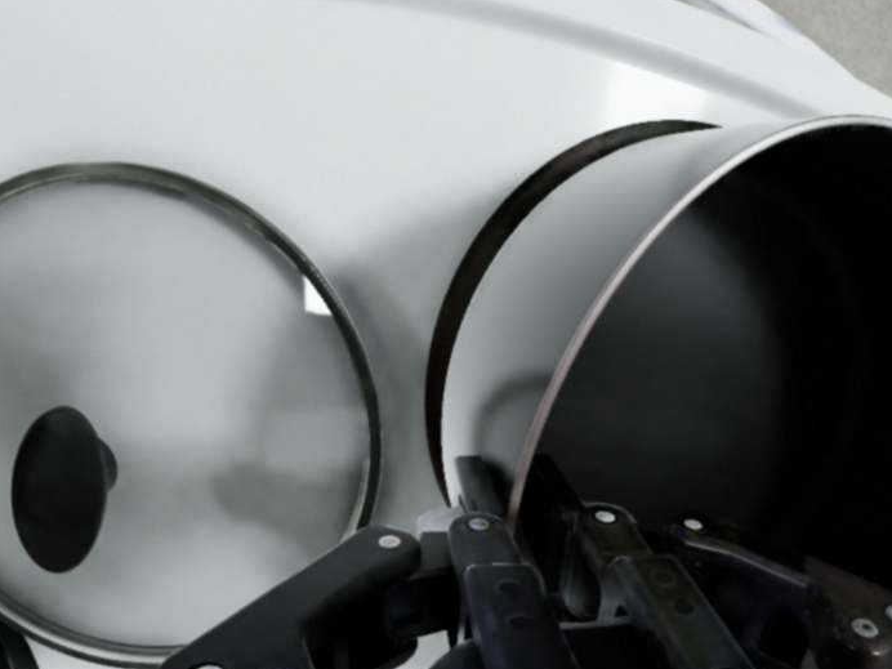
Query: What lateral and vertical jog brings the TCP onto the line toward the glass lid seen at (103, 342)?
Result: Left: 131mm; up: 30mm.
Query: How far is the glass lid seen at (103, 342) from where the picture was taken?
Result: 216mm.
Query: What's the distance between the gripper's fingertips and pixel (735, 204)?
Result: 164mm.
